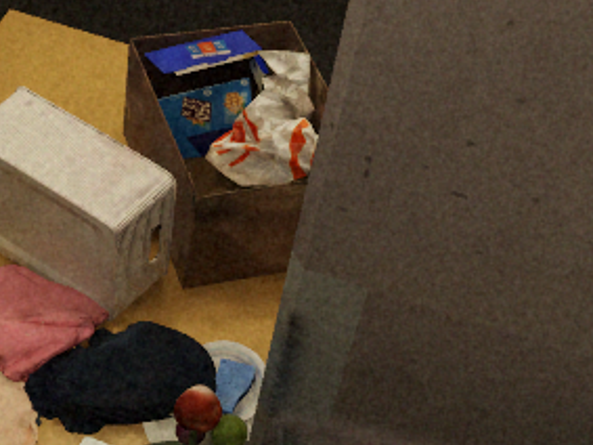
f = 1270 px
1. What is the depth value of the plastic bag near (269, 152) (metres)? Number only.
2.59
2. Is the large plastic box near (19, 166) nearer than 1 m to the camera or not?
no
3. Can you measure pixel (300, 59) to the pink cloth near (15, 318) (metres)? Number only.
0.78
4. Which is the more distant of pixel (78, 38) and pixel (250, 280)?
pixel (78, 38)
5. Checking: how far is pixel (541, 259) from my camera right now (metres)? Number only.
1.39
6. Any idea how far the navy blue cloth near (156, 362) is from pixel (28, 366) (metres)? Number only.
0.23
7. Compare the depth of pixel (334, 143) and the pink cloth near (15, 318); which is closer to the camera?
pixel (334, 143)
